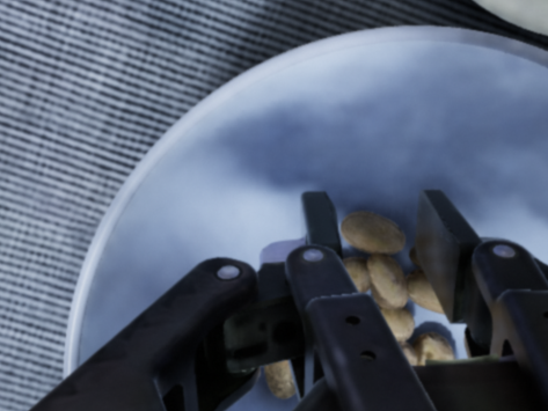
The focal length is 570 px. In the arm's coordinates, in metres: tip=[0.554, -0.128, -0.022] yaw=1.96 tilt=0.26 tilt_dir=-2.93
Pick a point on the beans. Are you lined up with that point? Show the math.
Beans: pixel (374, 237)
Going straight down, the gripper lands at: (357, 207)
Error right in the image ≈ 0.003 m
Error up in the image ≈ -0.008 m
Image right, in the arm's axes = (cos(yaw), sin(yaw)) = (cos(1.96), sin(1.96)) = (-0.379, 0.925)
Image up, in the arm's axes = (-sin(yaw), cos(yaw)) = (-0.925, -0.379)
Move = error right × image right + error up × image up = 0.003 × (-0.379, 0.925) + (-0.008) × (-0.925, -0.379) = (0.006, 0.006) m
New position = tip + move = (0.554, -0.128) + (0.006, 0.006) = (0.560, -0.122) m
Distance to move = √(0.006² + 0.006²) = 0.008 m
Lined up (within 0.02 m)? 0.008 < 0.02, so yes
